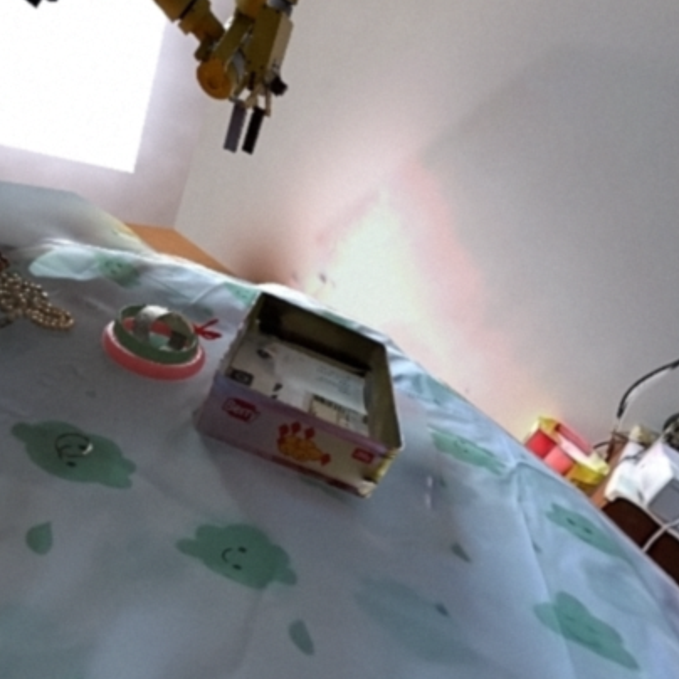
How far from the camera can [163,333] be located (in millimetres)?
415

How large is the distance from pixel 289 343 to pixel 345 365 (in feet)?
0.217

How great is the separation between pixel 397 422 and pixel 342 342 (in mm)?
164

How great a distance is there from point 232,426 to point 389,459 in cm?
11.5

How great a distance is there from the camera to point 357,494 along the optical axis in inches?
13.91

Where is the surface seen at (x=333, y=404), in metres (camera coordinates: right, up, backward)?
(-0.008, -0.066, -0.449)

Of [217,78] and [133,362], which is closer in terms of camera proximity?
[133,362]

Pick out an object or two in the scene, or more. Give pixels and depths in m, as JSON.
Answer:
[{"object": "open tin box", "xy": [271, 432], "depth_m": 0.333}, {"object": "pink bangle", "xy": [172, 372], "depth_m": 0.356}, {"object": "green bangle", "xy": [142, 348], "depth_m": 0.349}, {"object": "wristwatch", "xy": [178, 336], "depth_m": 0.405}]

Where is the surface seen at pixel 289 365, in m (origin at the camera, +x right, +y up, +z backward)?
(-0.053, -0.032, -0.481)

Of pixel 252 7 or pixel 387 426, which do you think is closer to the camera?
pixel 387 426

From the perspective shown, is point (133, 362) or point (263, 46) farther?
point (263, 46)

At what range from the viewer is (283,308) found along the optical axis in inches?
20.00

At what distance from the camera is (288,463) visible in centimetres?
34.3

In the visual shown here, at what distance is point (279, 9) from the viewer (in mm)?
832

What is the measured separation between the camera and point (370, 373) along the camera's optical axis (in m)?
0.522

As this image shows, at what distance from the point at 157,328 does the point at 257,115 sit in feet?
2.218

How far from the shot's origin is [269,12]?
81.5 cm

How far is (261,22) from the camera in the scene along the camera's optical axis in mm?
820
